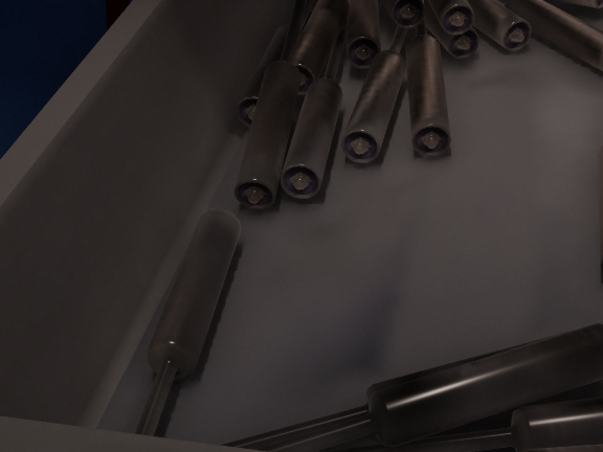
Say which is more distant from the camera: point (432, 246) or the dark metallic cylinder at pixel (471, 398).
Answer:
Point (432, 246).
What's the camera's distance to point (103, 161) in mm?
Answer:
About 224 millimeters.
I need to know which is nearer the camera, point (510, 68) or point (287, 281).
Answer:
Point (287, 281).
does the camera sit more than 130 millimeters from point (397, 158)
Answer yes or no.
Answer:
Yes.
How far is point (555, 276) from where the picture was taken in mm?
Answer:
About 235 millimeters.
Could you estimate how far point (578, 256) is from the camera in mm?
Answer:
About 241 millimeters.
Measure point (555, 276) to the dark metallic cylinder at pixel (471, 398), straight line. [mm]
Answer:
About 60 millimeters.
How far apart are point (397, 158) and point (432, 246) in real space, point to point in mm?
Answer:
About 40 millimeters.
